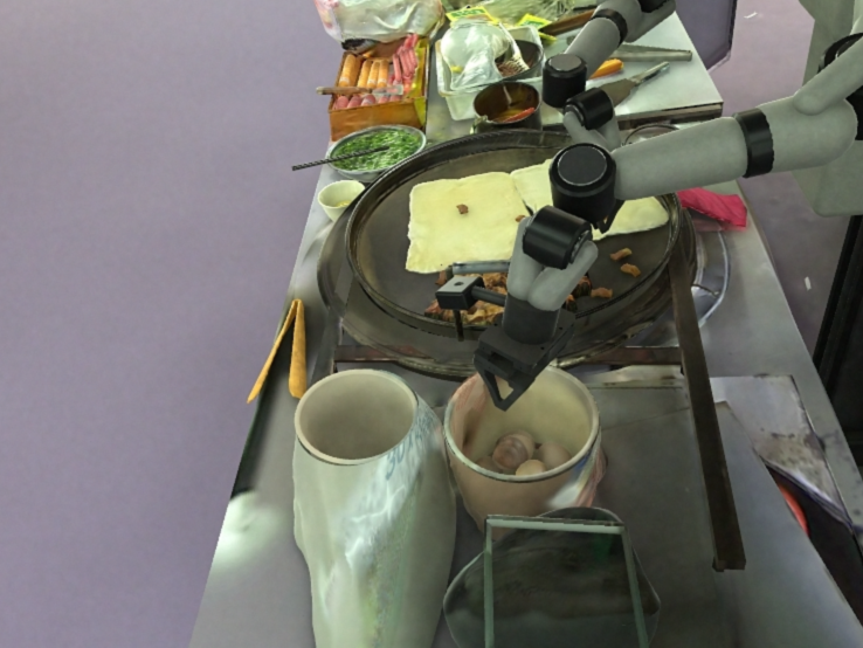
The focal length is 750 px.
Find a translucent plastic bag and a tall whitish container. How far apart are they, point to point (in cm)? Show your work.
Translucent plastic bag: pixel (460, 42), depth: about 180.5 cm
Tall whitish container: pixel (387, 569), depth: about 84.4 cm
Difference across the image: about 94.1 cm
Depth difference = 180.5 - 84.4 = 96.1 cm
Total distance = sqrt(difference across the image^2 + depth difference^2) = sqrt(94.1^2 + 96.1^2) = 134.5 cm
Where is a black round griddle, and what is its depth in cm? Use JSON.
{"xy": [384, 233], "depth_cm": 139.7}
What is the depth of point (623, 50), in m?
1.862
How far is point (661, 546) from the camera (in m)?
0.916
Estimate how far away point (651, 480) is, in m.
0.987
